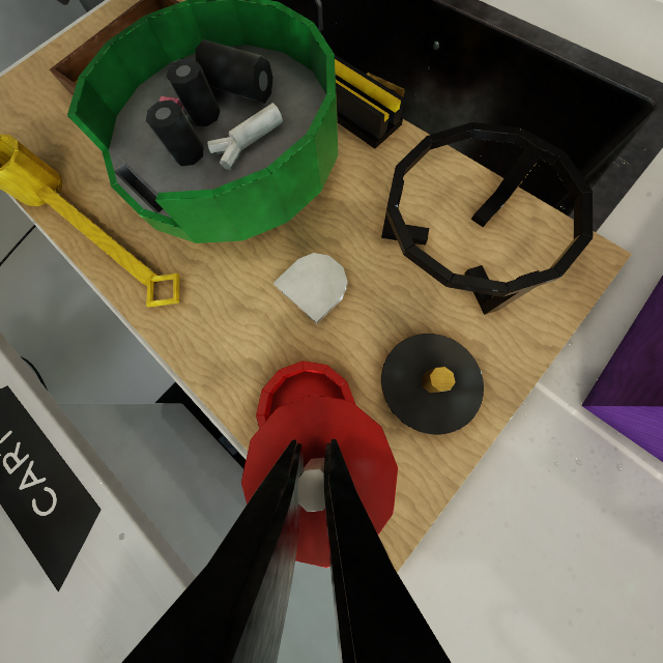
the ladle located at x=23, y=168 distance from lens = 21.2 centimeters
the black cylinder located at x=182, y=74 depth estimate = 16.3 centimeters
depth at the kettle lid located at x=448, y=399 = 16.7 centimeters
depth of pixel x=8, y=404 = 26.5 centimeters
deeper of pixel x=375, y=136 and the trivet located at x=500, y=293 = pixel x=375, y=136
